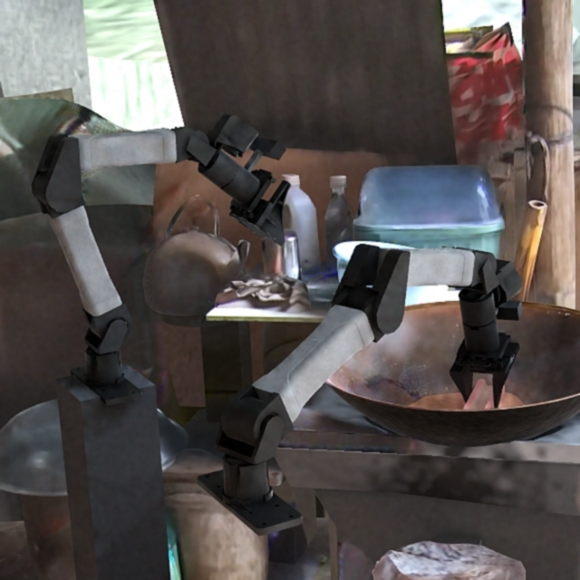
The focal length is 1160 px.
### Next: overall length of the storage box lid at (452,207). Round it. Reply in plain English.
It comes to about 0.3 m.

